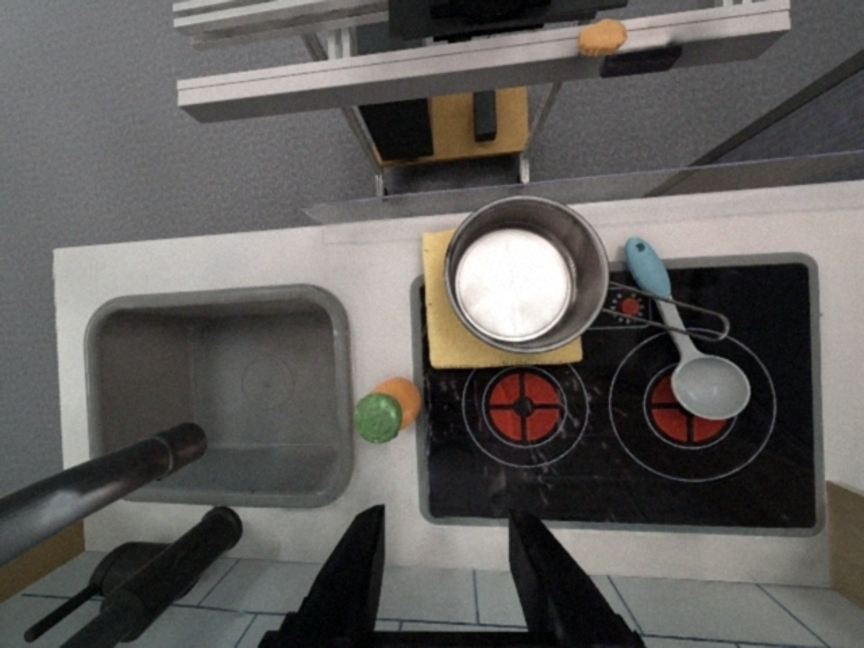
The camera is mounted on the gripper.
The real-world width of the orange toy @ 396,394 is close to 3.4 cm.
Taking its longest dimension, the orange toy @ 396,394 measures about 5.1 cm.
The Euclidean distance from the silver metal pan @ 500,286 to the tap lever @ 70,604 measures 34.0 cm.
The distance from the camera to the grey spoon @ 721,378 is 16.7 cm.
